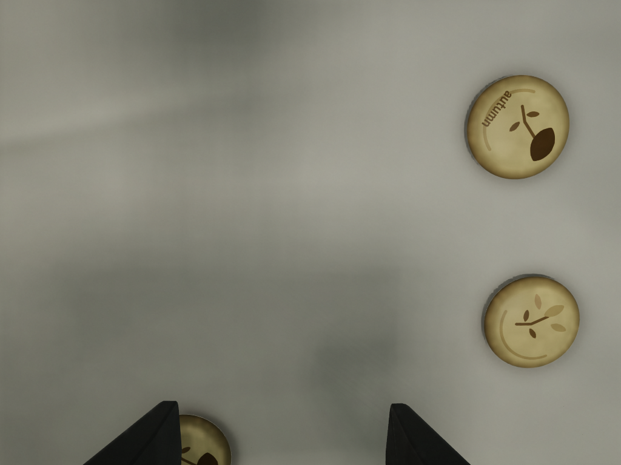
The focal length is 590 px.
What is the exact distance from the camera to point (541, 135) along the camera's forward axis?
0.463ft

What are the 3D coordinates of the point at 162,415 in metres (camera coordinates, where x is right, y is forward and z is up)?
(-0.025, 0.099, -0.031)

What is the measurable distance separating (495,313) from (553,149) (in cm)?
4.3

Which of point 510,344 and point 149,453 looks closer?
point 149,453

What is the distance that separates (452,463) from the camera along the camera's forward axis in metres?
0.082

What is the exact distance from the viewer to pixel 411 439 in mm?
91

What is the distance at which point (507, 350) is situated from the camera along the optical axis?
0.153 m

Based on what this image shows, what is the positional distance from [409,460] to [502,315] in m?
0.070

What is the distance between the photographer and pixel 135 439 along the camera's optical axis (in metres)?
0.089

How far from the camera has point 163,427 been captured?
97mm

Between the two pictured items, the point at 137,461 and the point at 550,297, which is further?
the point at 550,297

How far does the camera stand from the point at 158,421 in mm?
96

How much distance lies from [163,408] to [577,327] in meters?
0.107

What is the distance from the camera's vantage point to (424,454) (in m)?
0.085

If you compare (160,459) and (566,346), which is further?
(566,346)

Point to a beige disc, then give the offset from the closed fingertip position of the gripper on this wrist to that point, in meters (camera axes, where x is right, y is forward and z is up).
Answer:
[543,316], offset (0.064, 0.038, 0.016)

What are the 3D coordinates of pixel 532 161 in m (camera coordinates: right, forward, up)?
(0.054, 0.143, 0.017)
